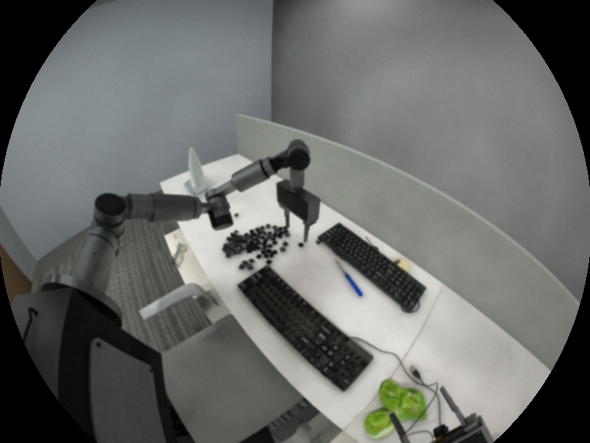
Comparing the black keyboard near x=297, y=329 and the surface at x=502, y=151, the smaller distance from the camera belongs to the black keyboard near x=297, y=329.
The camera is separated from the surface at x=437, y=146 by 5.0 feet.
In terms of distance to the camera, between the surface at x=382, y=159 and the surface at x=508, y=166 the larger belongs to the surface at x=382, y=159.
